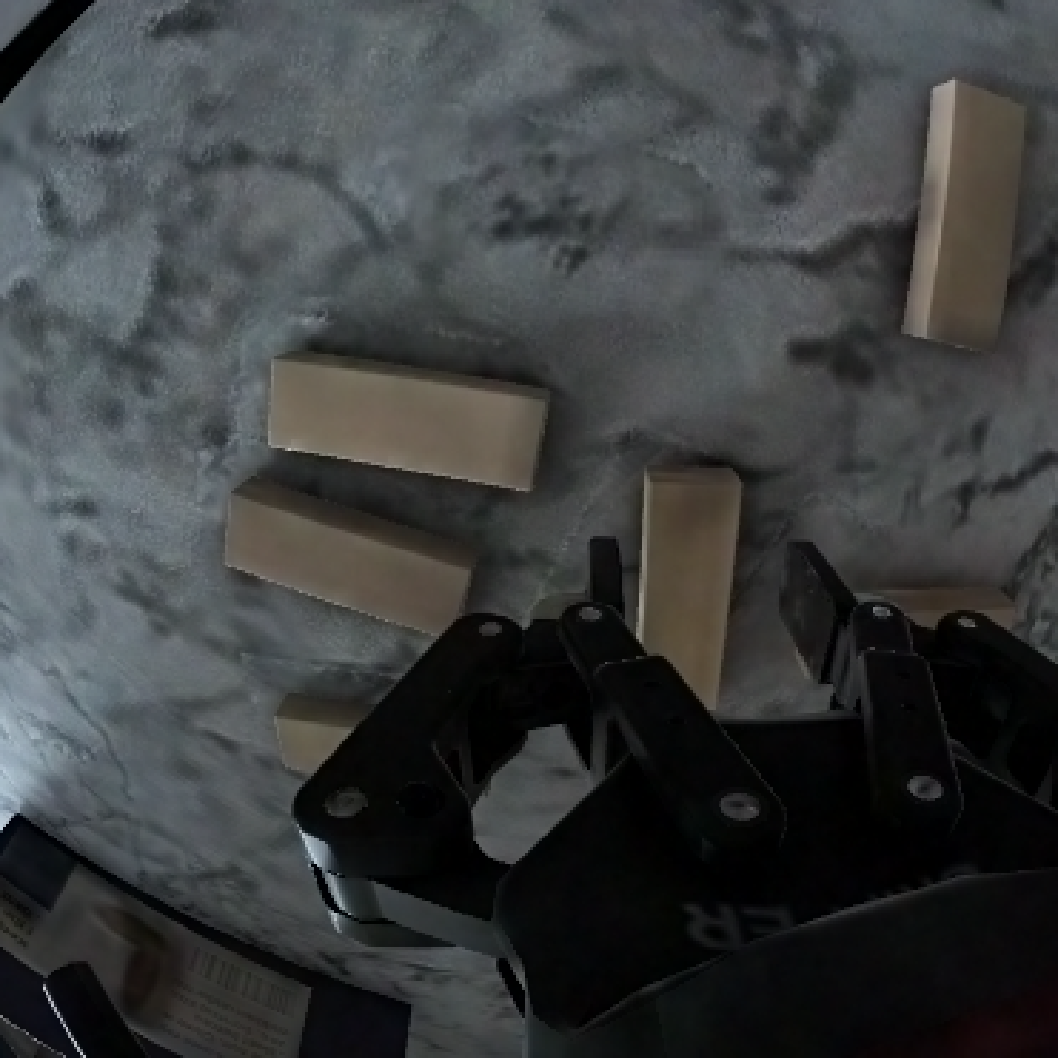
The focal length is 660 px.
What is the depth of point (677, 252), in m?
0.165
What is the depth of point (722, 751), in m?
0.081
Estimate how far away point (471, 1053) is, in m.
0.323
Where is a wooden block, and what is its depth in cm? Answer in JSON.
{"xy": [677, 614], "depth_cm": 18.6}
